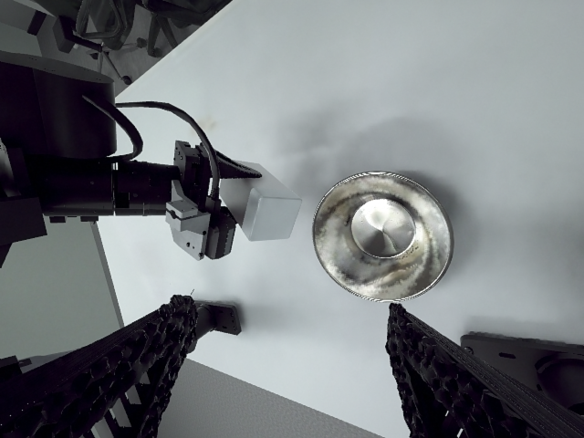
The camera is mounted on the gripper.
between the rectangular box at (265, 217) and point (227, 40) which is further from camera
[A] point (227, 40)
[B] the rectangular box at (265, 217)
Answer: [A]
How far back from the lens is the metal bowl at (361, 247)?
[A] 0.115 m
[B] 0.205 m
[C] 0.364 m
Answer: [C]
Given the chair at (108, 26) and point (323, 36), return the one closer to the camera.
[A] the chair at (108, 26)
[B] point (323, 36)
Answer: [B]
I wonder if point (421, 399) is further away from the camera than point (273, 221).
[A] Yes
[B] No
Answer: [B]
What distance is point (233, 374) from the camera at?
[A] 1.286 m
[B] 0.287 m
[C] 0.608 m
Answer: [C]
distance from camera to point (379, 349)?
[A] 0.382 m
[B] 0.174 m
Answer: [A]
